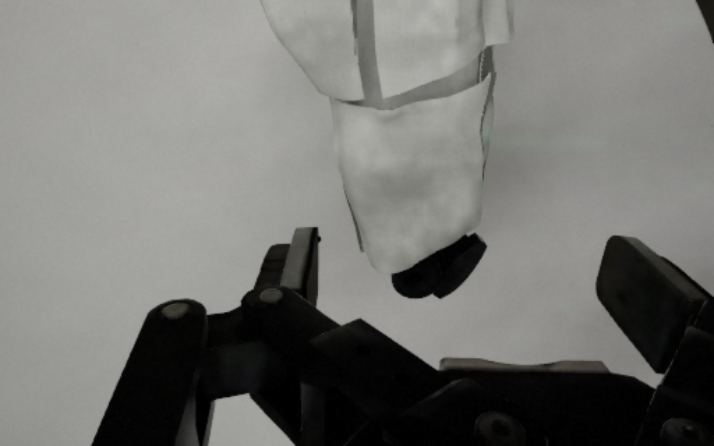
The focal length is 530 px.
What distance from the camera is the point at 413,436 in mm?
75

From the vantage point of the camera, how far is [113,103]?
18.69 inches

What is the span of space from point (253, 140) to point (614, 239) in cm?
38.6

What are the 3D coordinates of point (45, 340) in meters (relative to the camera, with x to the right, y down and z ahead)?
(-0.332, 0.125, 0.567)

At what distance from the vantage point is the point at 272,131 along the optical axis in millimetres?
488

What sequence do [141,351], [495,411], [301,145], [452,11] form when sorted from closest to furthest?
[495,411], [141,351], [452,11], [301,145]

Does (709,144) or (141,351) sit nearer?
(141,351)

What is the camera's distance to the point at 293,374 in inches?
4.59

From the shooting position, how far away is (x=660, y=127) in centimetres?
49.5

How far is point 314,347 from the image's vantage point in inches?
3.57

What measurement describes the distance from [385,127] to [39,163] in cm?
41.1

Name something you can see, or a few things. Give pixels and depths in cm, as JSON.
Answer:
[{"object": "white cloth towel", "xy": [406, 197], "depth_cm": 22.6}]

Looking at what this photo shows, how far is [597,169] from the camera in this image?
1.668ft

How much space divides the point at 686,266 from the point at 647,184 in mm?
108

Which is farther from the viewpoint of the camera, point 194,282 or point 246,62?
point 194,282

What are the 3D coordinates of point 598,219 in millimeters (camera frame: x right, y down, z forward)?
(240, -3, 528)

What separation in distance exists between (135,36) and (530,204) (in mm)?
390

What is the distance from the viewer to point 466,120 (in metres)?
0.23
